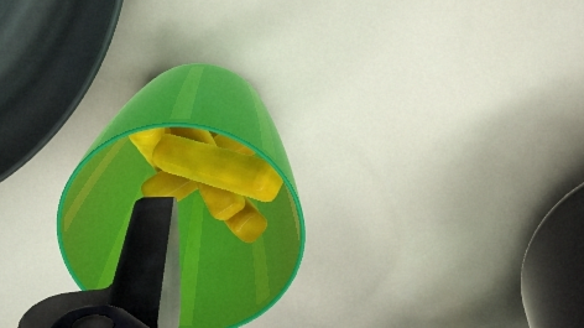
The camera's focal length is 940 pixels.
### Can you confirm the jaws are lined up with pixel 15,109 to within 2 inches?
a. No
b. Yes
a

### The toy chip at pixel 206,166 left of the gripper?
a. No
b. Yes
b

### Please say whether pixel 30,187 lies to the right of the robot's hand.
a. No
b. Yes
a

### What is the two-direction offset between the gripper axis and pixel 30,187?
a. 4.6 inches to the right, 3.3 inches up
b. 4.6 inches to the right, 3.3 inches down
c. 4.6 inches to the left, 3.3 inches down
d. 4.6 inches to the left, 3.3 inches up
c

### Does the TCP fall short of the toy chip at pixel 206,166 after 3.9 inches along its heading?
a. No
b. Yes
b

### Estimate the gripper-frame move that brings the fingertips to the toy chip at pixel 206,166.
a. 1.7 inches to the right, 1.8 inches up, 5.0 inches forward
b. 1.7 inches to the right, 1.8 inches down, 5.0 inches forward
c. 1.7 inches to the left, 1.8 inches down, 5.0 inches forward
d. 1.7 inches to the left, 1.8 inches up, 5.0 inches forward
c

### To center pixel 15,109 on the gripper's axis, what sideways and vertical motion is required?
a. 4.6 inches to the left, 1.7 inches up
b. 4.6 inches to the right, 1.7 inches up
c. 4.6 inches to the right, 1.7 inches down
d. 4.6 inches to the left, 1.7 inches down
d

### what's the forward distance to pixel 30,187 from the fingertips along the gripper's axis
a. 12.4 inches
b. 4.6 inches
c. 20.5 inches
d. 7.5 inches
d

